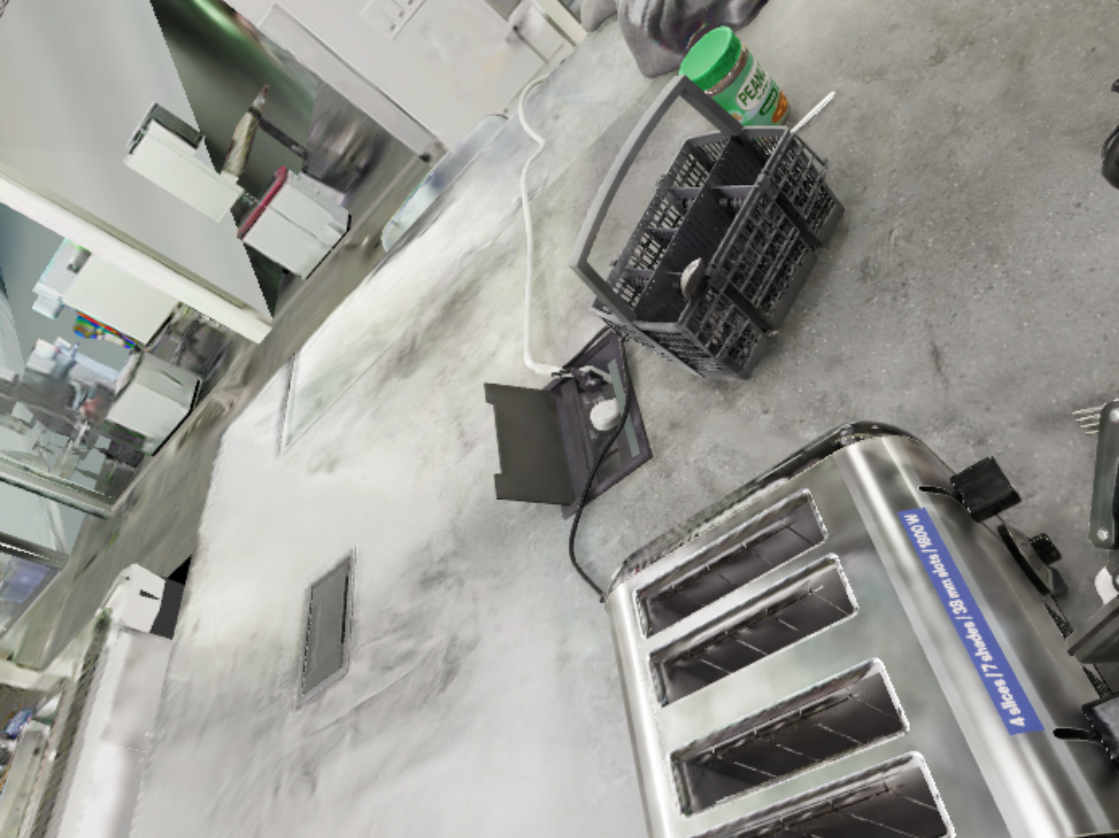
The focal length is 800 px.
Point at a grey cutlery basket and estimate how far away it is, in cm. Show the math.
Pixel: (779, 216)
Endpoints: (641, 344), (763, 125)
Span in pixels = sqrt((763 - 641)^2 + (344 - 125)^2) = 251 px
Actual span ≈ 24.2 cm
Distance from the camera = focal length * actual span / span in pixels = 800 * 24.2 / 251 = 77.1 cm
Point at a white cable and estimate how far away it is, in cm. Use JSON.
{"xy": [531, 132], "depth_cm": 144.3}
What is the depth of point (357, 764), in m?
1.03
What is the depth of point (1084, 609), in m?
0.51
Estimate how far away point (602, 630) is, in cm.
81.5
